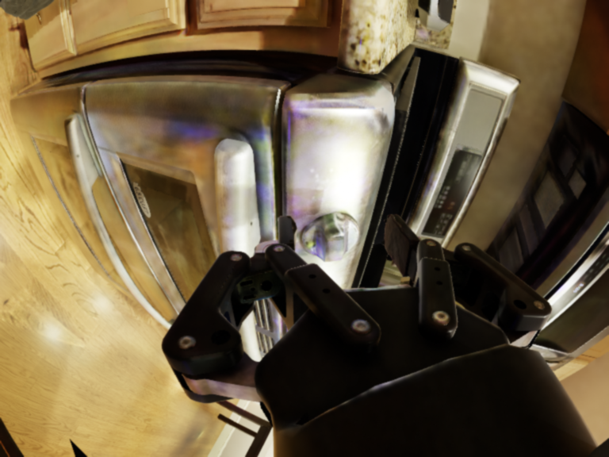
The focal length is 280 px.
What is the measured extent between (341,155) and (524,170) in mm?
870

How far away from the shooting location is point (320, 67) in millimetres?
244

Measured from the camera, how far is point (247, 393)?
0.070m

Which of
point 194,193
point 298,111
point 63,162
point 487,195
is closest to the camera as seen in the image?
point 298,111

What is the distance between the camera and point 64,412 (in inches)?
29.46

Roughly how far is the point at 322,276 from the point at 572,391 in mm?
1963

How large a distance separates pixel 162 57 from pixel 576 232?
2.899 feet

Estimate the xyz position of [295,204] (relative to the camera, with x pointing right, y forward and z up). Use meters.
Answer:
(-0.007, 0.216, 0.019)

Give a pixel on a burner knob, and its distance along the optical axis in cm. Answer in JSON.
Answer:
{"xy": [322, 242], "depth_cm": 23.1}

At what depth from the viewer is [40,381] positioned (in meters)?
0.644

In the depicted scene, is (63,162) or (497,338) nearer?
(497,338)

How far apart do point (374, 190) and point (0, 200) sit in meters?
0.978

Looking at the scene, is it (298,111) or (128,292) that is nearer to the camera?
(298,111)

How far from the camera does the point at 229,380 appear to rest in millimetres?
70

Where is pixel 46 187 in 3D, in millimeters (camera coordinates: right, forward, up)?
(-744, 555, 118)

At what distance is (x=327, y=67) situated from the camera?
249mm

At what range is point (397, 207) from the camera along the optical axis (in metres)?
0.843

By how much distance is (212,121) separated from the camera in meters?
0.201
